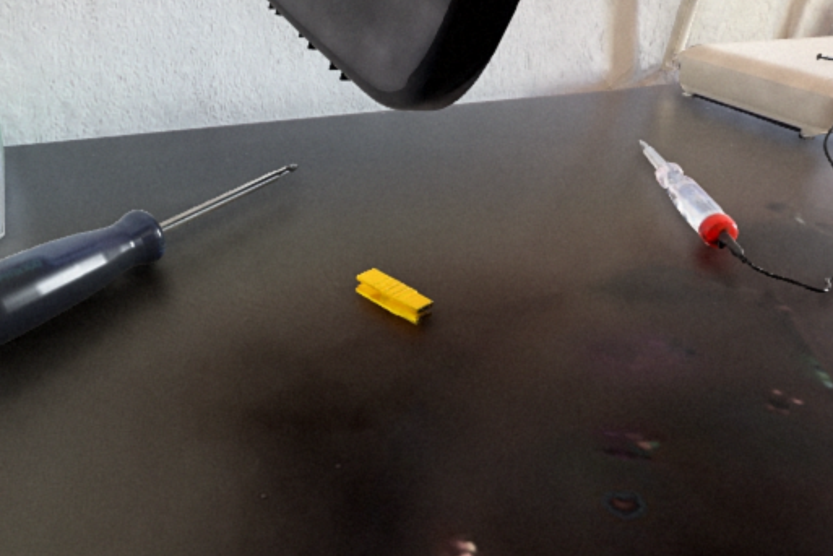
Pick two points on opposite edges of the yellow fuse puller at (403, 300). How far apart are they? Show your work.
Real size ≈ 3.2 cm
Edges: (357, 275), (431, 316)
Size in pixels = √((431 − 357)² + (316 − 275)²) = 85 px
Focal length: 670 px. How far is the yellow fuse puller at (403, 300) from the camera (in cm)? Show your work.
Depth = focal length × real size ÷ size in pixels = 670 × 3.2 ÷ 85 = 25.2 cm
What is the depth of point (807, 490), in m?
0.175
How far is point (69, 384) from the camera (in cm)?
20.5
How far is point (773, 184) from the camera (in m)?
0.359
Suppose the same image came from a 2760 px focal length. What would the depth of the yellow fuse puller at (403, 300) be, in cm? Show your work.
Depth = focal length × real size ÷ size in pixels = 2760 × 3.2 ÷ 85 = 103.9 cm
